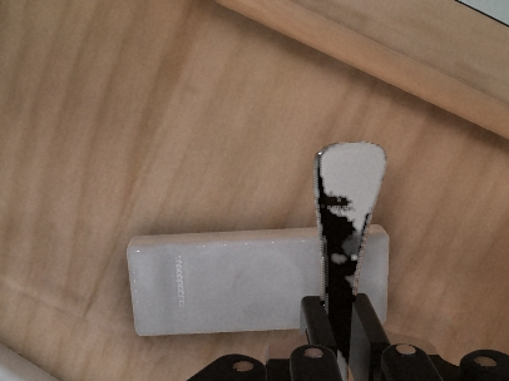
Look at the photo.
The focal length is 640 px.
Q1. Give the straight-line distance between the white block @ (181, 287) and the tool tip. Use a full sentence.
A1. Right now, the white block @ (181, 287) is 62 mm from the gripper tips.

